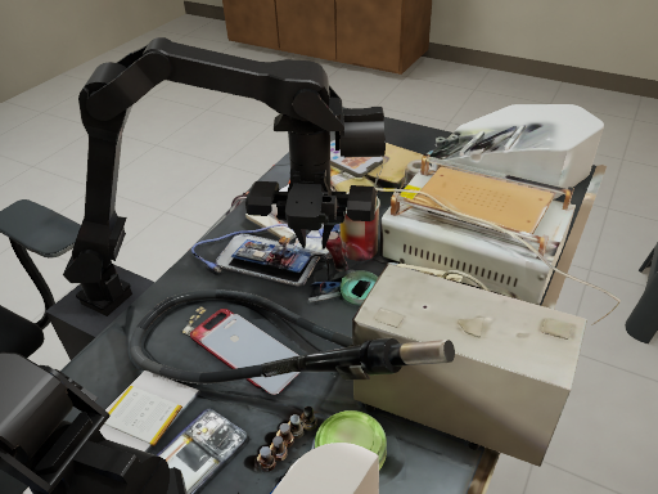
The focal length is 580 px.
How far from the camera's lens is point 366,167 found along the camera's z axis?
1187 mm

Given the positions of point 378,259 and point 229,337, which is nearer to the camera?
point 229,337

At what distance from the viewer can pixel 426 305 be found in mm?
698

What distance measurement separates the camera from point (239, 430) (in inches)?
30.29

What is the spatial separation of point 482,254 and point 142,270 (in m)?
1.54

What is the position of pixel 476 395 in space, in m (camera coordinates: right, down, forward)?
(0.172, 0.173, 0.674)

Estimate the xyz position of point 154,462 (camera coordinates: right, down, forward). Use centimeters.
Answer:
(-14.6, 18.1, 48.5)

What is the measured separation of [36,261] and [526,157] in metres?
1.85

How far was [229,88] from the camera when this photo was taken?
28.23 inches

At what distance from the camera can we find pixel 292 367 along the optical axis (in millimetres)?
729

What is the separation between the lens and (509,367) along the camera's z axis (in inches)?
24.65

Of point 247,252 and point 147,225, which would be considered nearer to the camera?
point 247,252

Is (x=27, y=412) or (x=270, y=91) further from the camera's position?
(x=270, y=91)

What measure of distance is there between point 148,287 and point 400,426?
0.49 meters

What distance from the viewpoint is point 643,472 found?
1.47 meters

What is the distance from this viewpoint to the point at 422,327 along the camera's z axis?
26.46 inches

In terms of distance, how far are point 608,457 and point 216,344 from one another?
3.833ft
